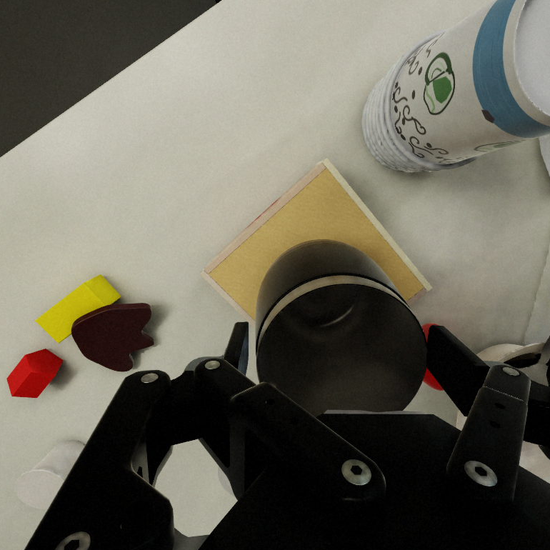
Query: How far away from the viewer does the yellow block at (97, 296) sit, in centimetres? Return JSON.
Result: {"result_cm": 29}
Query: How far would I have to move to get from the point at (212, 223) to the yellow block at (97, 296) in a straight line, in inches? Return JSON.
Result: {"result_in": 5}
